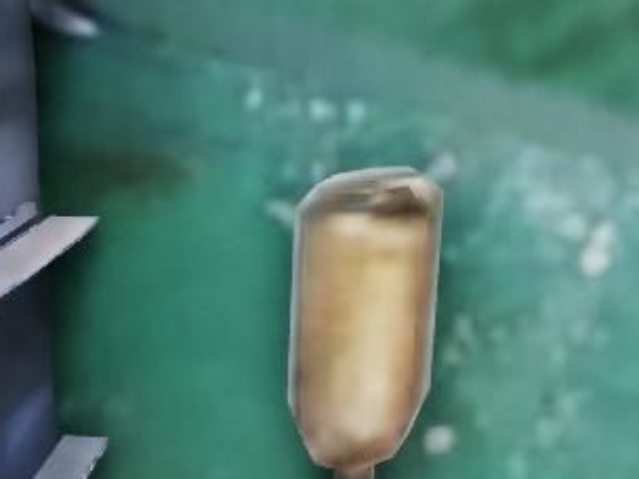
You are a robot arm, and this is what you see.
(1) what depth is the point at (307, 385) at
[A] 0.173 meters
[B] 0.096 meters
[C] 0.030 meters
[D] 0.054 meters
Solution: [A] 0.173 meters
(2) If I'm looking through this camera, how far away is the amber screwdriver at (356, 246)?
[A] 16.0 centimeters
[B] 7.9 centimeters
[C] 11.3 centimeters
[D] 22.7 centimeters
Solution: [A] 16.0 centimeters
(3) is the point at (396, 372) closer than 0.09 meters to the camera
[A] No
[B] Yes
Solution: [A] No
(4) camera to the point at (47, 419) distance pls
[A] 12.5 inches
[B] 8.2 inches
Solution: [B] 8.2 inches
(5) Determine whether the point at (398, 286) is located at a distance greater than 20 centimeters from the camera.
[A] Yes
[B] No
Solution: [B] No
